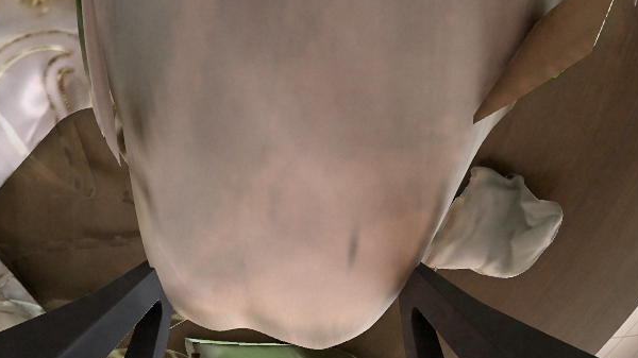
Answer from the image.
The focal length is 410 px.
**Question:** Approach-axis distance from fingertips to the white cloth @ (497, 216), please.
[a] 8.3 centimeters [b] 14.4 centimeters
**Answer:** [a]

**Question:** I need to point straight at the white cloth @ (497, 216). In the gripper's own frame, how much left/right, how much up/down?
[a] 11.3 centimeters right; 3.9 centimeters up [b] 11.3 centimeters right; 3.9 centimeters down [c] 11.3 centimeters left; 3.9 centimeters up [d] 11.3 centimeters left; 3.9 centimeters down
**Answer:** [b]

